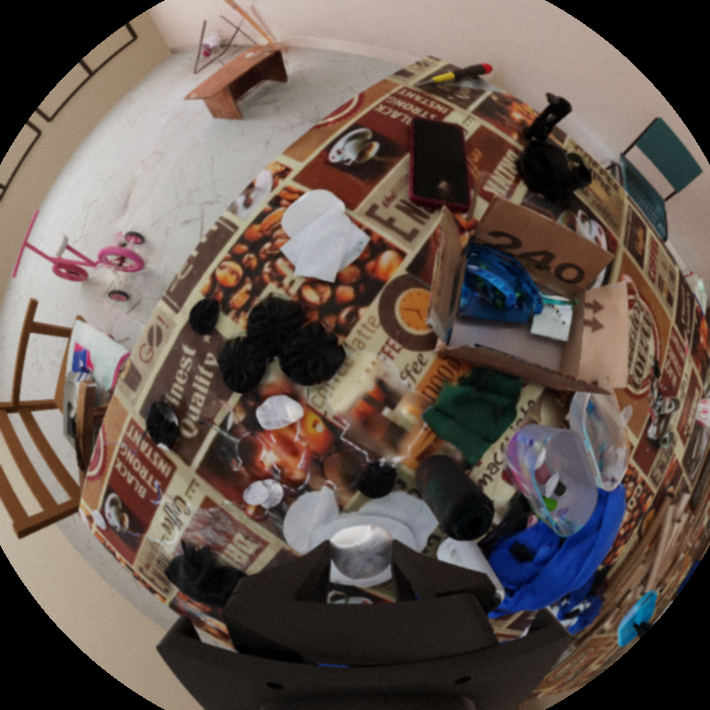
The depth of the surface at 118,401 is 27.0 centimetres.
Measured from the camera, the closer of the surface at 55,403 and the surface at 636,311 is the surface at 636,311.
A straight line from the surface at 575,544 to the surface at 432,88 would be 68.5 centimetres long.
Between the surface at 118,401 and the surface at 333,195, the distance is 37.6 centimetres.
Of the two, the surface at 575,544 and the surface at 465,79, the farther is the surface at 465,79.
The camera sees the surface at 333,195 at a depth of 28.0 centimetres.
